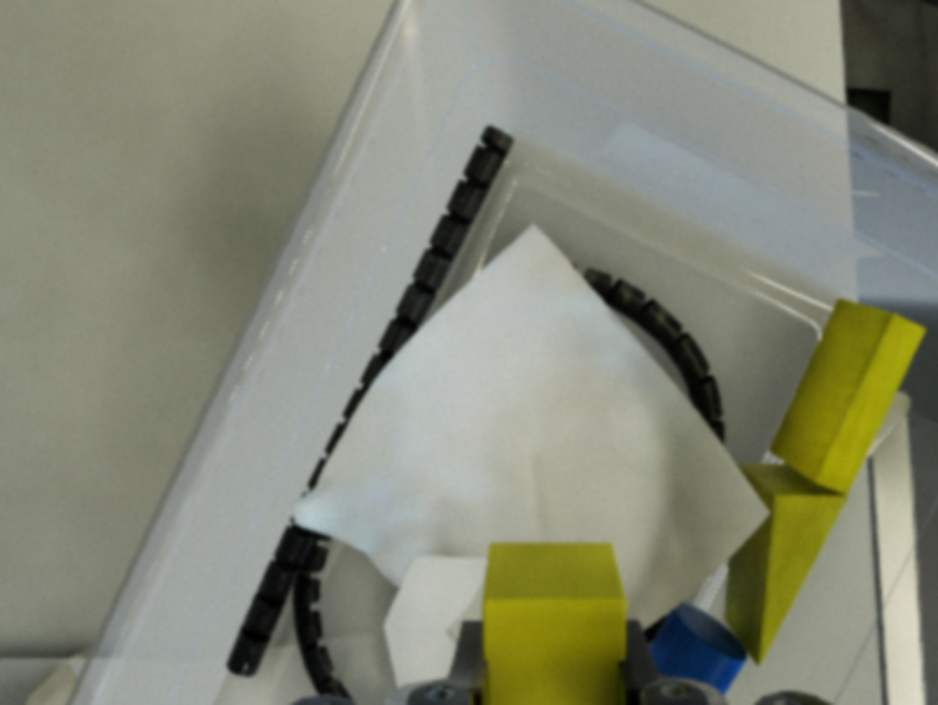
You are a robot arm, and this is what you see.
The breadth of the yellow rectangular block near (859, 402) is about 31 millimeters.
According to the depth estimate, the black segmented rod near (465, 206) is 264 millimeters from the camera.
